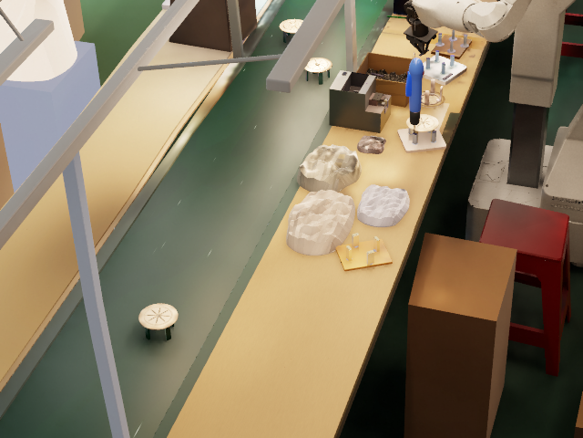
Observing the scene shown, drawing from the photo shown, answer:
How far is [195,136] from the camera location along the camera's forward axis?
4318 mm

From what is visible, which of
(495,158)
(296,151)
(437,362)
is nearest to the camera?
(437,362)

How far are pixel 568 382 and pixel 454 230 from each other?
3.091 ft

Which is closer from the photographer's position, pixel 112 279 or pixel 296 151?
pixel 112 279

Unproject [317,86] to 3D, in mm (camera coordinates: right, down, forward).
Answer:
(94, -479, 4560)

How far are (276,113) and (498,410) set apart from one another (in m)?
1.28

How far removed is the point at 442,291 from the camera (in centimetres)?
389.1

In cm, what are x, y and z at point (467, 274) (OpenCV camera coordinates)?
(55.2, 17.3, 395.3)

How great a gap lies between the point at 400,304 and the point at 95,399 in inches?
68.16

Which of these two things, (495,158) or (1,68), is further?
(495,158)

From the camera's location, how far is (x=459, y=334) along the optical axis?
385.8 cm

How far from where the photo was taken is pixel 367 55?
4.52m

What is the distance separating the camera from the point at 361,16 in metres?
4.97

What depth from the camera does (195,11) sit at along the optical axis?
4.69 metres

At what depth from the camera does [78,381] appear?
11.058 feet

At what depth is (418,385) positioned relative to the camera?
13.237ft

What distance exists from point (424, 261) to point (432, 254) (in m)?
0.05
